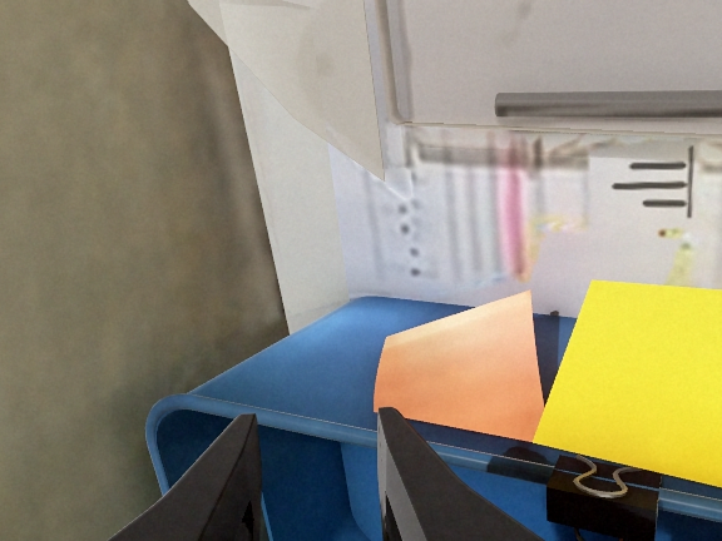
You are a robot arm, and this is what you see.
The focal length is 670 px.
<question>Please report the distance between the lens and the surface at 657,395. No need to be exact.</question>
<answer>Approx. 14 centimetres</answer>
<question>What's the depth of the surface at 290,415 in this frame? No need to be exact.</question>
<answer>Approx. 19 centimetres</answer>
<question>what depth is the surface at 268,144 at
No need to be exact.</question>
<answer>Approx. 27 centimetres</answer>
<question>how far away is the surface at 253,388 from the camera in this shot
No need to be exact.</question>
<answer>Approx. 21 centimetres</answer>
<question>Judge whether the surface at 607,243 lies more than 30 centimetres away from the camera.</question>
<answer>Nope</answer>
